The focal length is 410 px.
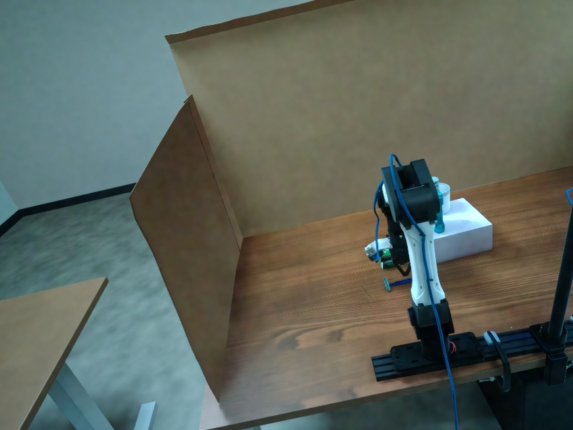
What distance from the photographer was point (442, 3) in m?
1.278

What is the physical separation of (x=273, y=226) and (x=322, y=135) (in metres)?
0.421

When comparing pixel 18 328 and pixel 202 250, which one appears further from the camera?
pixel 18 328

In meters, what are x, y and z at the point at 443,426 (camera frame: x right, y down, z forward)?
(0.605, 0.814, 1.572)

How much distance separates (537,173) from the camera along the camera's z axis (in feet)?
5.163

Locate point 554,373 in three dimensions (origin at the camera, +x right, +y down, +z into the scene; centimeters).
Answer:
(59.6, 35.2, 89.8)

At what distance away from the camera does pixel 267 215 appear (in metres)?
1.645

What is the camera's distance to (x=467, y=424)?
1552mm

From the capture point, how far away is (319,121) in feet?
4.796

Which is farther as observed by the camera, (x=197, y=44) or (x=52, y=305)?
(x=52, y=305)

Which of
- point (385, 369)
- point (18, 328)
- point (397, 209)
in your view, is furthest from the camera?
point (18, 328)

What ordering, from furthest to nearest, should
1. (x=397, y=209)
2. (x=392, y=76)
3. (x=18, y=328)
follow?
(x=18, y=328), (x=392, y=76), (x=397, y=209)

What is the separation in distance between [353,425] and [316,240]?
78.4cm

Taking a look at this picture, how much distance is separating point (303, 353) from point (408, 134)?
2.845 feet

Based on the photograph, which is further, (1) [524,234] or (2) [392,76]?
(2) [392,76]

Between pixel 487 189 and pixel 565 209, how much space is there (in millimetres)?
284

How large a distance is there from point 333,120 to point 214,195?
1.618 ft

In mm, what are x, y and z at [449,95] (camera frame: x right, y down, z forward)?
(568, -417, 1419)

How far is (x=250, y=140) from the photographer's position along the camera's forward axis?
1.491 meters

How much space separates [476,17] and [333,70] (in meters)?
0.480

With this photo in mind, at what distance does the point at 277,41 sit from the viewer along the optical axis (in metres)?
1.331

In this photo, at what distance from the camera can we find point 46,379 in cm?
124.8

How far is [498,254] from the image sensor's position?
48.51 inches
